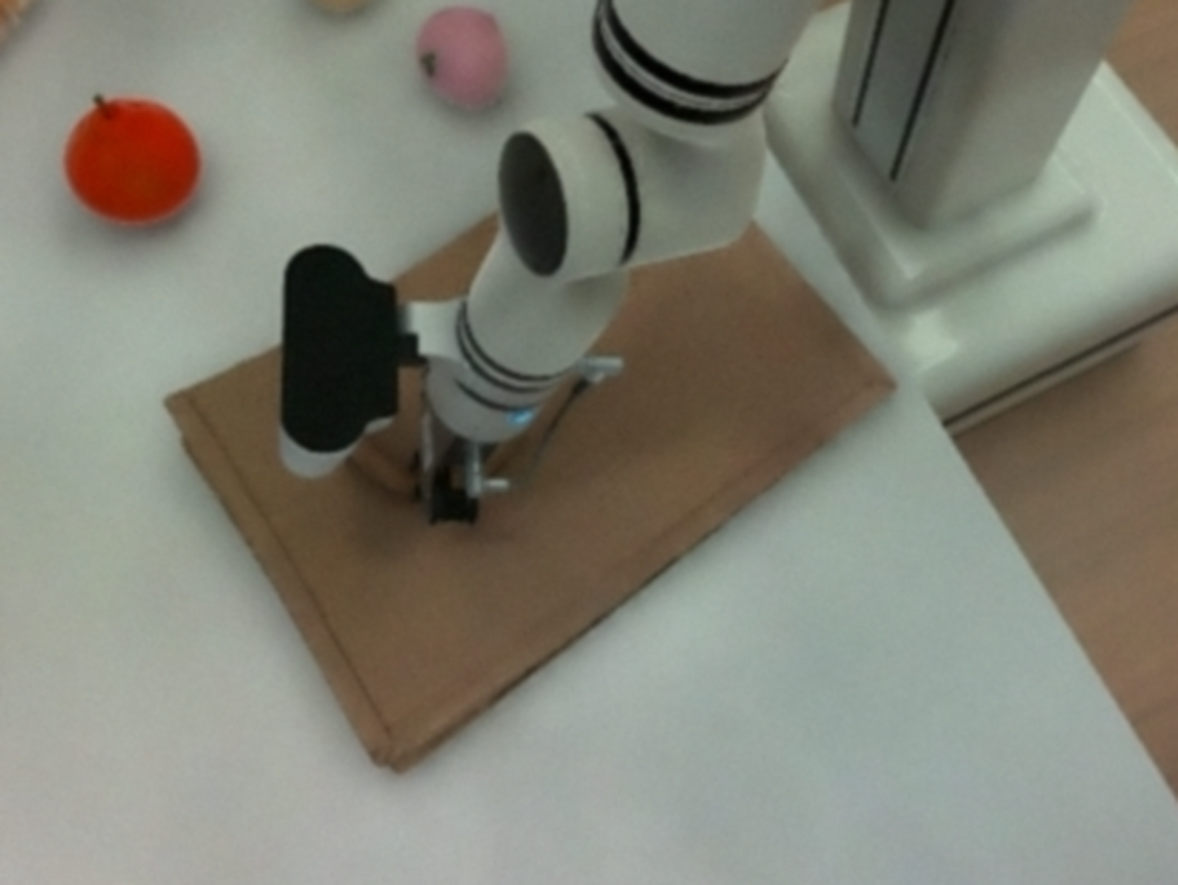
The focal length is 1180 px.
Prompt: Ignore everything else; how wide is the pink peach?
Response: 63 mm

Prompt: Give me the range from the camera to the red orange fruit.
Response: The camera is 763 mm from the red orange fruit.

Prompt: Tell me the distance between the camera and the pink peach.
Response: It's 798 mm away.

